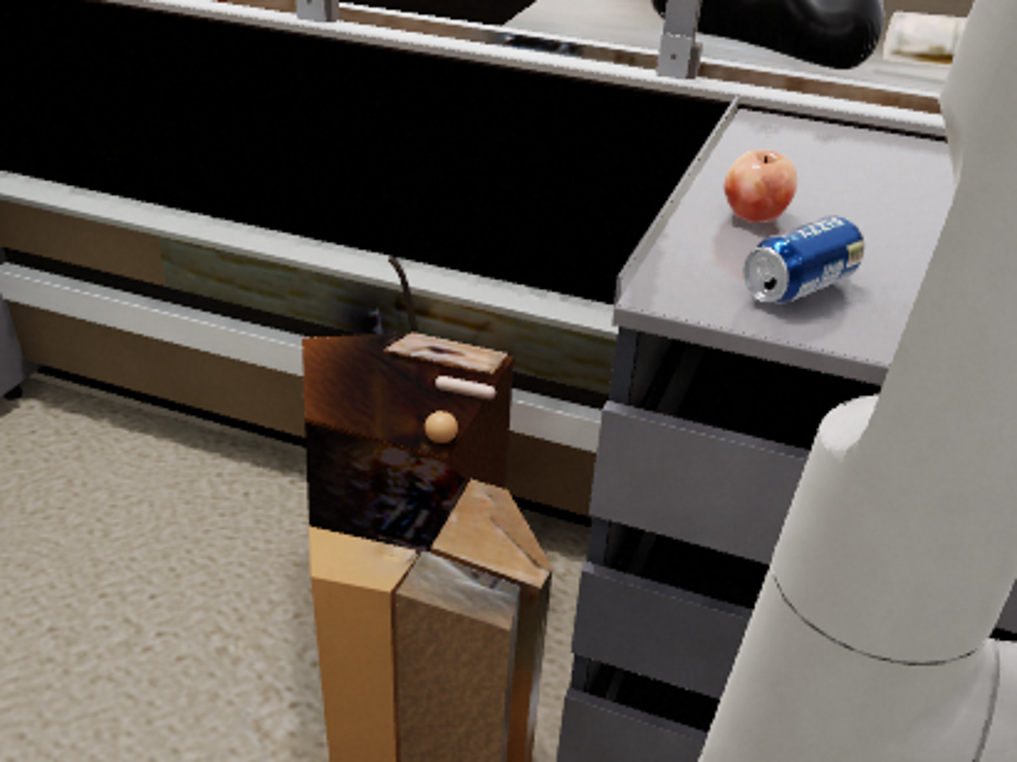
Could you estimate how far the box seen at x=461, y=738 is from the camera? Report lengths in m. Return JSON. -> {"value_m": 1.41}
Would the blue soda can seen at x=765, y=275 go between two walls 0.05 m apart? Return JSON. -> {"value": false}
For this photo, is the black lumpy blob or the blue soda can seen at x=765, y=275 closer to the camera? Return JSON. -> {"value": "blue soda can"}
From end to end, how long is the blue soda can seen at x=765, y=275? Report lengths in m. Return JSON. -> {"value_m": 0.13}
